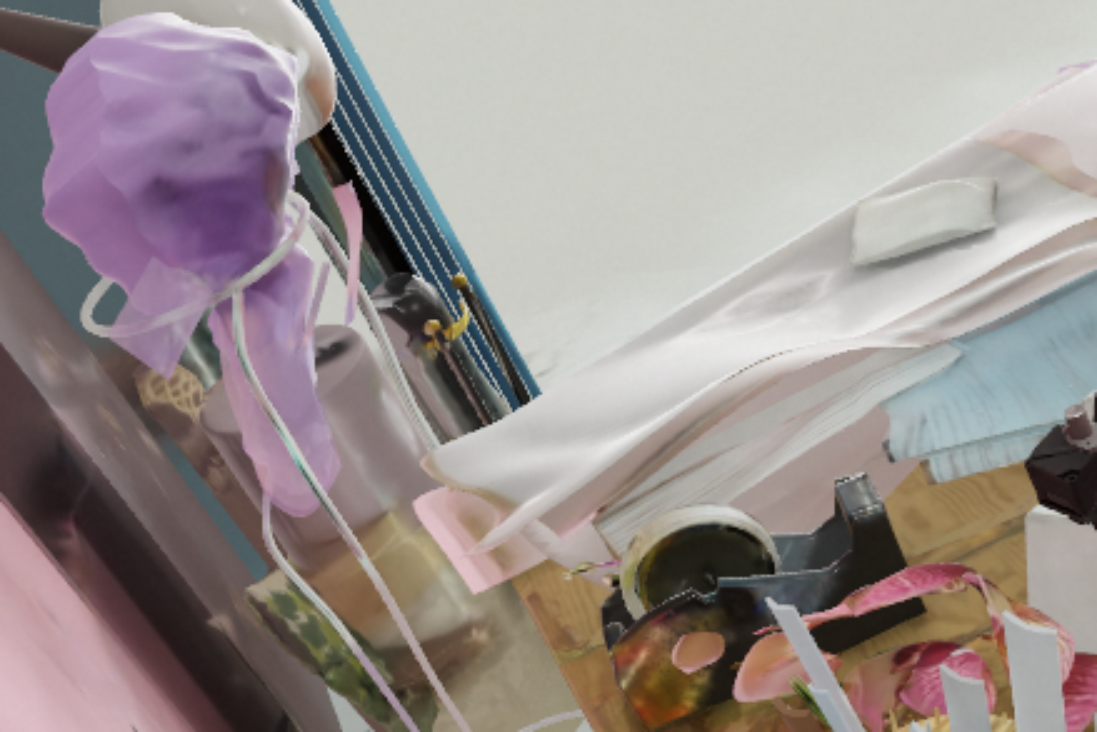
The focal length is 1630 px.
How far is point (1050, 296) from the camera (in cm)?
106.8
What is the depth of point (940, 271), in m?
1.12
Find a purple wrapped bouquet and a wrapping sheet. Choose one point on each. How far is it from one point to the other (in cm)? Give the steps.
Purple wrapped bouquet: at (131, 103), depth ≈ 118.0 cm
Wrapping sheet: at (663, 385), depth ≈ 111.0 cm
Difference across the image ≈ 43.9 cm
Depth difference = 118.0 − 111.0 = 7.0 cm
Straight-line distance = √(difference across the image² + depth difference²) = √(43.9² + 7.0²) = 44.5 cm
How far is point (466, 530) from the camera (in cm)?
118.9
